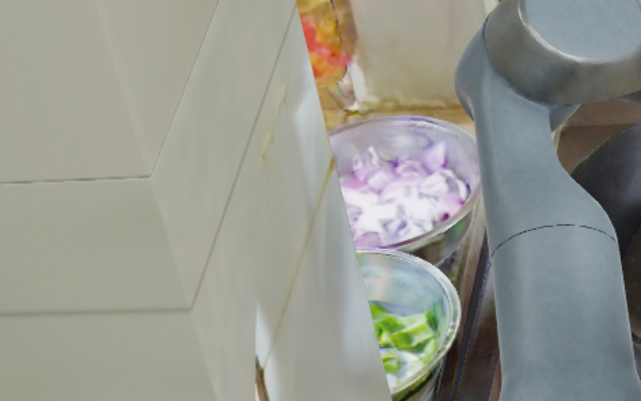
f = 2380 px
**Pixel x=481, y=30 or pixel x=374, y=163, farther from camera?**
Pixel x=374, y=163

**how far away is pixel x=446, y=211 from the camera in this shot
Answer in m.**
~2.39 meters

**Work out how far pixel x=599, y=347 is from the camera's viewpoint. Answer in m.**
~1.55 meters

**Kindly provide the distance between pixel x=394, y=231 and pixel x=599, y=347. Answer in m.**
~0.83 meters

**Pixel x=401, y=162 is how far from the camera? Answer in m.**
~2.46 meters

